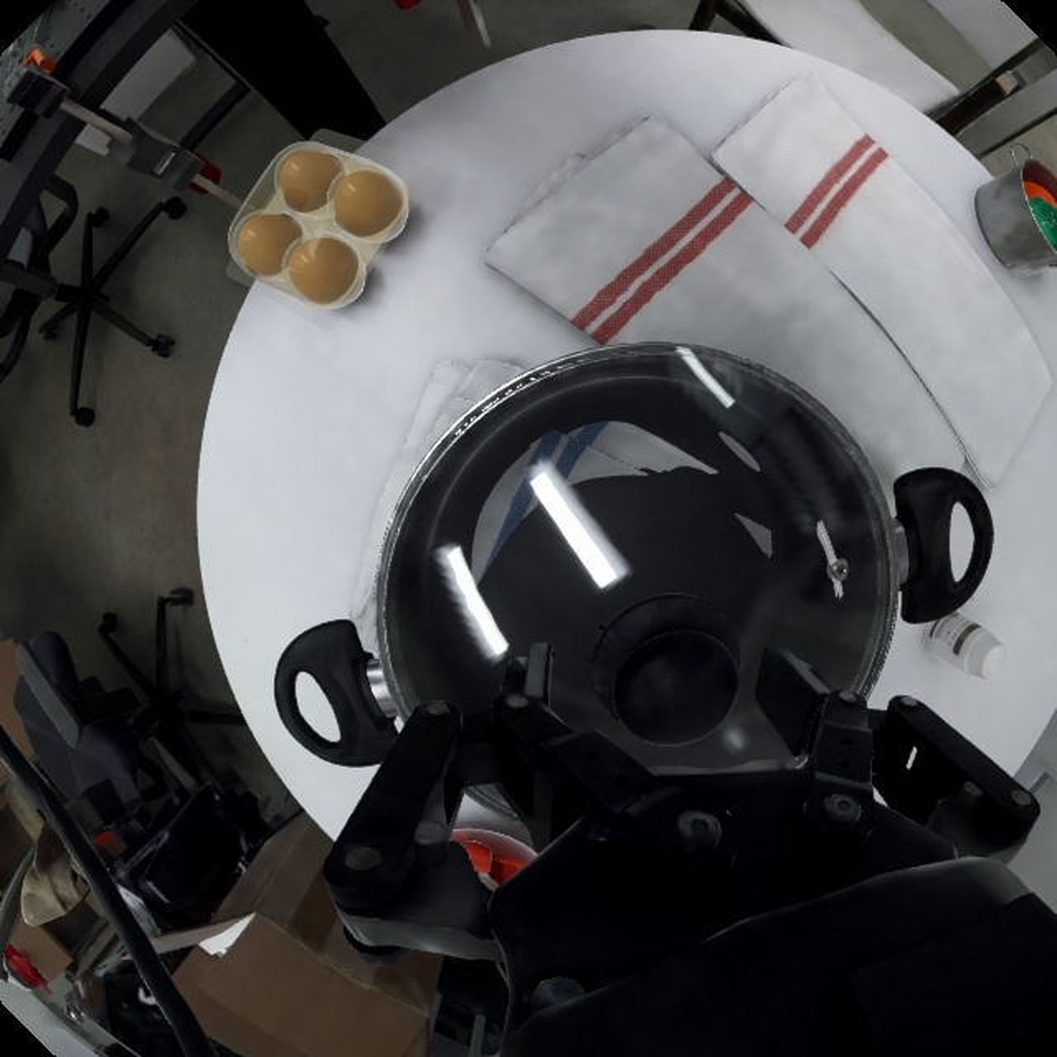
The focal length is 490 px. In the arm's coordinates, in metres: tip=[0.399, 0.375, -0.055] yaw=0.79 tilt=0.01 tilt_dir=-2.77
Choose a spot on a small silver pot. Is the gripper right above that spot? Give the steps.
Small silver pot: pixel (1008, 256)
Where the gripper would land: (648, 646)
Gap right in the picture ≈ 0.333 m
Gap up in the picture ≈ 0.265 m
Picture right, in the arm's axes = (cos(yaw), sin(yaw)) = (cos(0.79), sin(0.79)) = (0.704, 0.710)
Picture up, in the arm's axes = (-sin(yaw), cos(yaw)) = (-0.710, 0.704)
Move = gap right × picture right + gap up × picture up = 0.333 × (0.704, 0.710) + 0.265 × (-0.710, 0.704) = (0.046, 0.423) m
Goal = tip + move = (0.399, 0.375) + (0.046, 0.423) = (0.445, 0.798) m
Distance to move = √(0.046² + 0.423²) = 0.425 m
Lined up (within 0.02 m)? 0.425 ≥ 0.02, so no
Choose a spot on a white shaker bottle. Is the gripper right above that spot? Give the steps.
White shaker bottle: pixel (960, 644)
Where the gripper would land: (648, 646)
Gap right in the picture ≈ 0.265 m
Gap up in the picture ≈ -0.047 m
Picture right, in the arm's axes = (cos(yaw), sin(yaw)) = (cos(0.79), sin(0.79)) = (0.704, 0.710)
Picture up, in the arm's axes = (-sin(yaw), cos(yaw)) = (-0.710, 0.704)
Move = gap right × picture right + gap up × picture up = 0.265 × (0.704, 0.710) + (-0.047) × (-0.710, 0.704) = (0.220, 0.155) m
Goal = tip + move = (0.399, 0.375) + (0.220, 0.155) = (0.619, 0.530) m
Distance to move = √(0.220² + 0.155²) = 0.269 m
Lined up (within 0.02 m)? 0.269 ≥ 0.02, so no
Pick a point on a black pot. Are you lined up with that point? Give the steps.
Black pot: pixel (331, 663)
Where the gripper would land: (648, 646)
Gap right in the picture ≈ -0.142 m
Gap up in the picture ≈ -0.033 m
Picture right, in the arm's axes = (cos(yaw), sin(yaw)) = (cos(0.79), sin(0.79)) = (0.704, 0.710)
Picture up, in the arm's axes = (-sin(yaw), cos(yaw)) = (-0.710, 0.704)
Move = gap right × picture right + gap up × picture up = -0.142 × (0.704, 0.710) + (-0.033) × (-0.710, 0.704) = (-0.077, -0.124) m
Goal = tip + move = (0.399, 0.375) + (-0.077, -0.124) = (0.322, 0.251) m
Distance to move = √((-0.077)² + (-0.124)²) = 0.146 m
Lined up (within 0.02 m)? 0.146 ≥ 0.02, so no
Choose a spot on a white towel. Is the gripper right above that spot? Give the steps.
White towel: pixel (917, 289)
Where the gripper would land: (648, 646)
Gap right in the picture ≈ 0.217 m
Gap up in the picture ≈ 0.204 m
Picture right, in the arm's axes = (cos(yaw), sin(yaw)) = (cos(0.79), sin(0.79)) = (0.704, 0.710)
Picture up, in the arm's axes = (-sin(yaw), cos(yaw)) = (-0.710, 0.704)
Move = gap right × picture right + gap up × picture up = 0.217 × (0.704, 0.710) + 0.204 × (-0.710, 0.704) = (0.008, 0.298) m
Goal = tip + move = (0.399, 0.375) + (0.008, 0.298) = (0.407, 0.673) m
Distance to move = √(0.008² + 0.298²) = 0.298 m
Lined up (within 0.02 m)? 0.298 ≥ 0.02, so no
